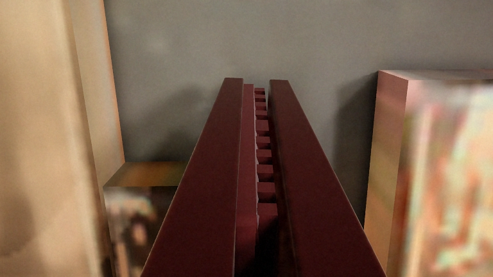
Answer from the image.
How far are the pincers' tips from the spot at [386, 120] in centimetres? Leave out the unit.
Answer: 3.3
quick check: the spot at [160, 174] left or right of the tool tip
Answer: left
Please give the horizontal and the vertical move that line up the jaws with the spot at [100, 131]. In centimetres, please. Leave out the unit. Count right and up as positive.
Answer: -3.5, -0.3
